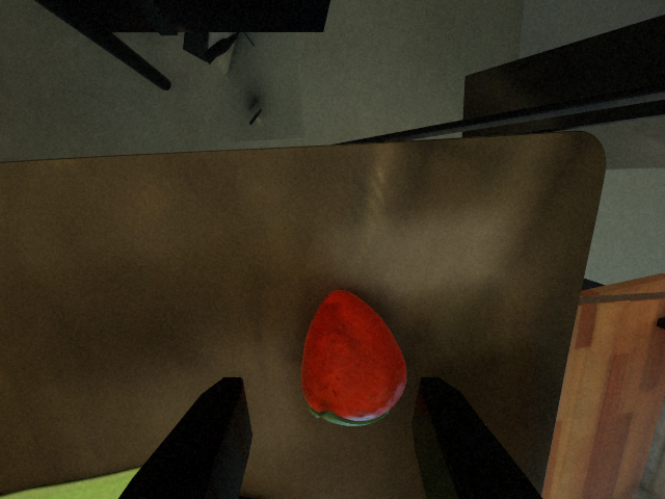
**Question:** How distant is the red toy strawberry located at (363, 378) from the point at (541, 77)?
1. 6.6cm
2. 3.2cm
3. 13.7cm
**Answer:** 3. 13.7cm

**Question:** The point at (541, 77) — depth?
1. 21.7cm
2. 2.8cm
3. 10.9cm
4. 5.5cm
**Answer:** 3. 10.9cm

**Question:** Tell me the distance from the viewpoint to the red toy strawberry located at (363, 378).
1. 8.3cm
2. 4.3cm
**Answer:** 1. 8.3cm

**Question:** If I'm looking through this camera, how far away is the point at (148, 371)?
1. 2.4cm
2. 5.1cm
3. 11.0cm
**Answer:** 3. 11.0cm

